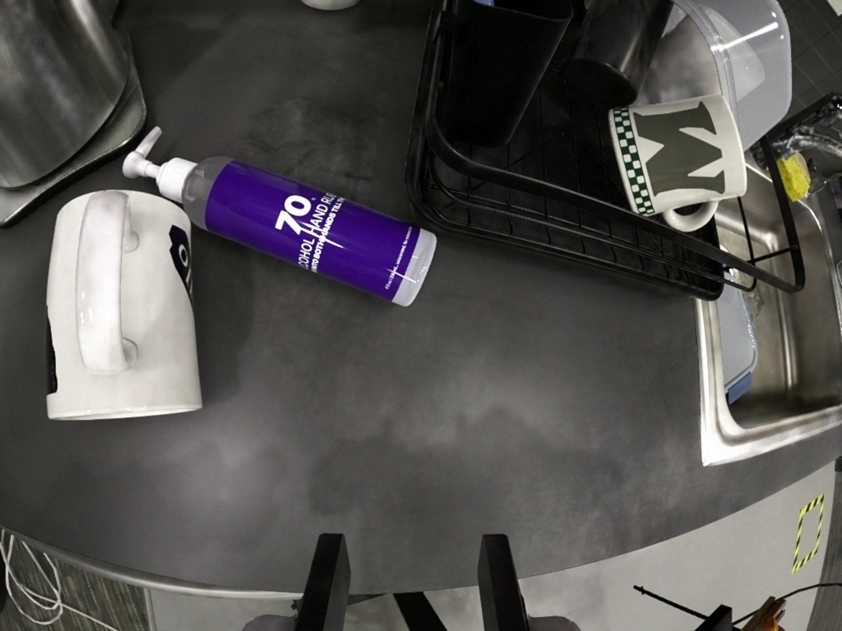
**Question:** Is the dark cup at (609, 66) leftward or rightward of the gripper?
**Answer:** Right.

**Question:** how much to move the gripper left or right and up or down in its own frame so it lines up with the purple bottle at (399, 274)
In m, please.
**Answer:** Left 0.01 m and up 0.05 m.

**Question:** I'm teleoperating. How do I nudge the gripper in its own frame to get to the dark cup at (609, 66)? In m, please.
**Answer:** Right 0.14 m, up 0.19 m and forward 0.20 m.

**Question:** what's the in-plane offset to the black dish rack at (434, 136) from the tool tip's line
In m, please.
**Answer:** Right 0.01 m and up 0.12 m.

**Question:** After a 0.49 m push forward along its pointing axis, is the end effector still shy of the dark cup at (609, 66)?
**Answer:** No.

